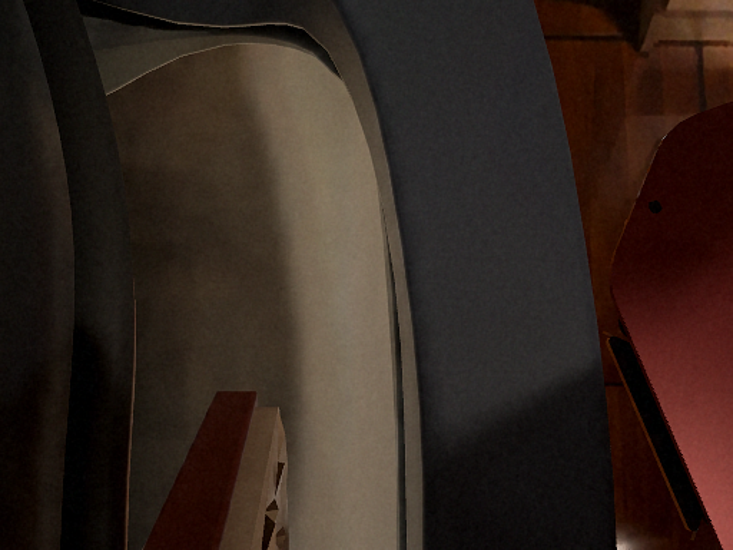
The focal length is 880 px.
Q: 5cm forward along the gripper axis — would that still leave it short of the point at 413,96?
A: nope
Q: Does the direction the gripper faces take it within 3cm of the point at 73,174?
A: nope
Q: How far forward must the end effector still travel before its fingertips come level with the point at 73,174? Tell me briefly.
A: 4.5cm more.
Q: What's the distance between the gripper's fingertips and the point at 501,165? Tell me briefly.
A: Around 3.7cm to the point at 501,165.
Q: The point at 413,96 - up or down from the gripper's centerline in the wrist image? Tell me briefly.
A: It's up.
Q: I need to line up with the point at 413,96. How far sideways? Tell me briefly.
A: Probably 0.9cm to the left.
